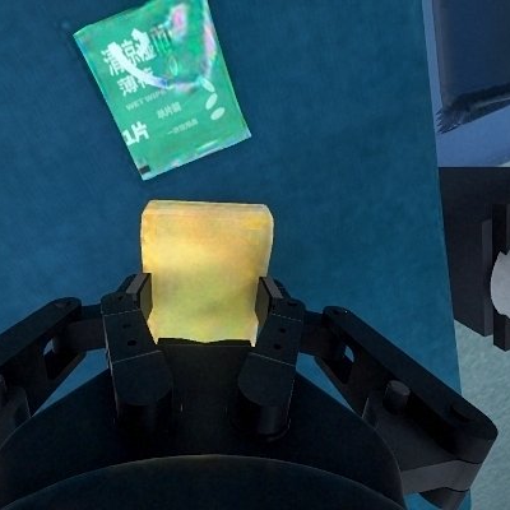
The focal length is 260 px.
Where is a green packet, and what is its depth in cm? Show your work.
Location: (153, 54)
Opposite edges: (108, 106), (224, 59)
Apparent size = sqrt((224 - 108)**2 + (106 - 59)**2) = 125 px
Physical size ~ 8.7 cm
Distance = focal length * physical size / apparent size = 260 * 8.7 / 125 = 18.1 cm
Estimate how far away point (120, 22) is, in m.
0.168
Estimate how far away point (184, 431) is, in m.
0.055
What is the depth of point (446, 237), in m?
0.287
